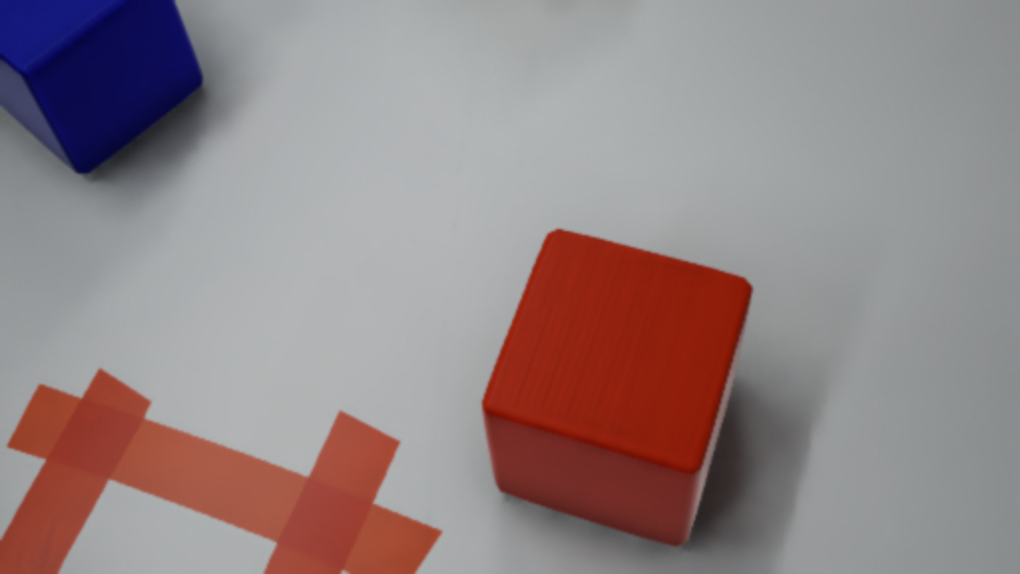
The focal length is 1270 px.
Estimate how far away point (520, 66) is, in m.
0.384
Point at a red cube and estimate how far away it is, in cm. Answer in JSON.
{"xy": [572, 389], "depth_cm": 27.5}
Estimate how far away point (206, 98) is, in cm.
38.3
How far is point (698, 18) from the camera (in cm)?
39.0
